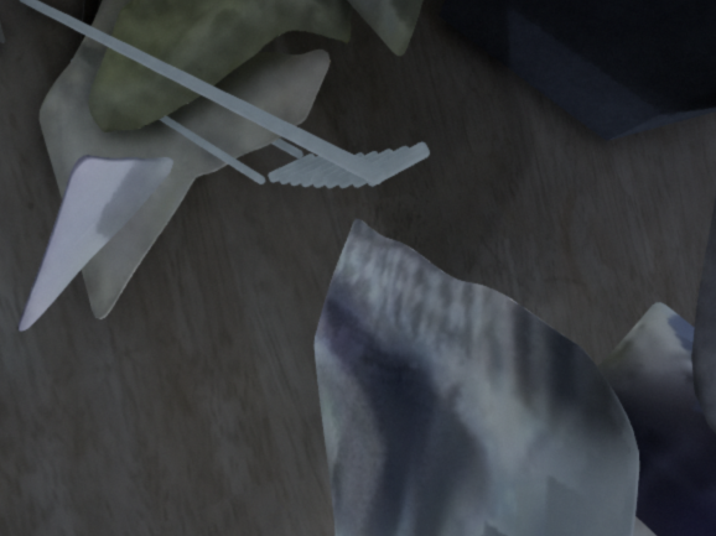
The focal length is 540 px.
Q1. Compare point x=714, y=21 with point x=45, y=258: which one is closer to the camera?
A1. point x=45, y=258

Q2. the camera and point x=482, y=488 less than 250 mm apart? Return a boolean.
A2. True

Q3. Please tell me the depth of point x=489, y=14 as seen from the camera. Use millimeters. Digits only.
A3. 310

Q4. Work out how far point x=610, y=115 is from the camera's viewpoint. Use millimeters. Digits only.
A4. 343

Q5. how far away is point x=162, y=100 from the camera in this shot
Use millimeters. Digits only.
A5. 213

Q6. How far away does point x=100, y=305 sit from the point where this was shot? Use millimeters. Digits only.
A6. 208

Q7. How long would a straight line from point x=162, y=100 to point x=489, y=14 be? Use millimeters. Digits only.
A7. 197

